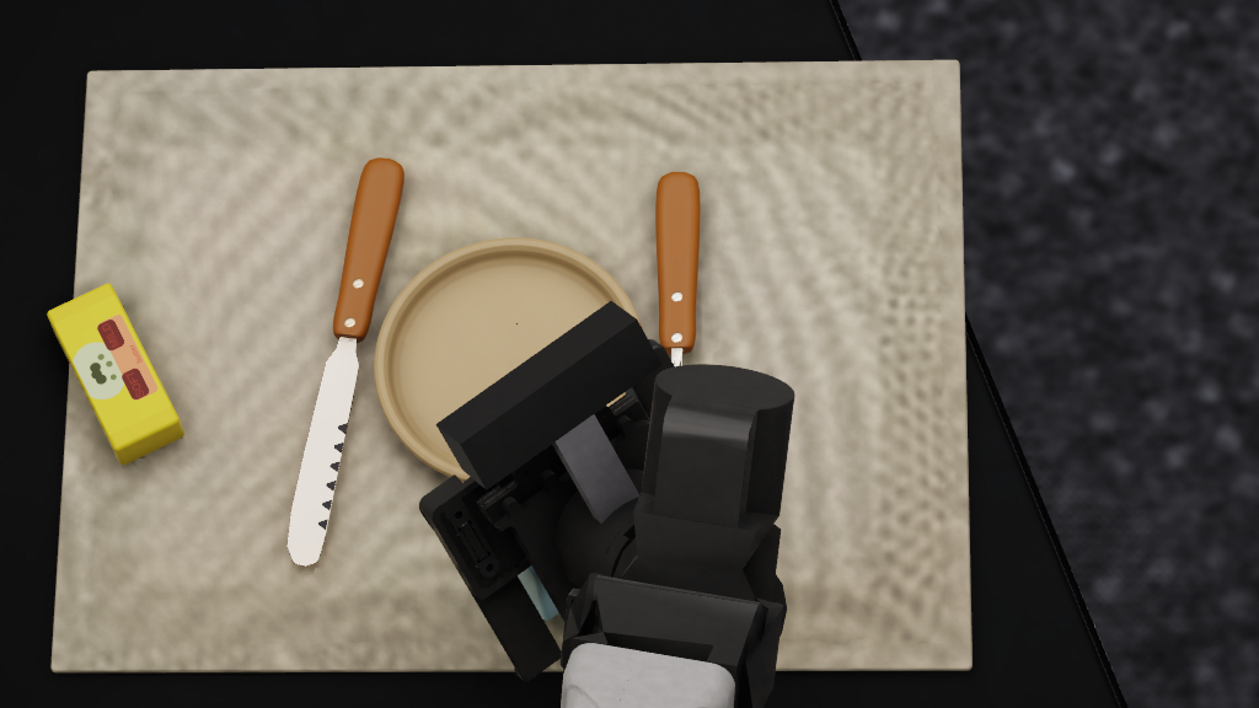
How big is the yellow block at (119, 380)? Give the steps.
Physical size ≈ 8.2 cm
Endpoints: (78, 297), (154, 451)
Size in the image = √((154 − 78)² + (451 − 297)²) = 172 px
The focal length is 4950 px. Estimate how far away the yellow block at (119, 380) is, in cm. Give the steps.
Depth = focal length × physical size ÷ size in the image = 4950 × 8.2 ÷ 172 = 236.0 cm
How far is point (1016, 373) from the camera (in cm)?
307.5
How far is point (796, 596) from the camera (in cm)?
222.7
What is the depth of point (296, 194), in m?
2.327
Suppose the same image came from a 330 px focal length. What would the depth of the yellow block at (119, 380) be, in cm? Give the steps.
Depth = focal length × physical size ÷ size in the image = 330 × 8.2 ÷ 172 = 15.7 cm
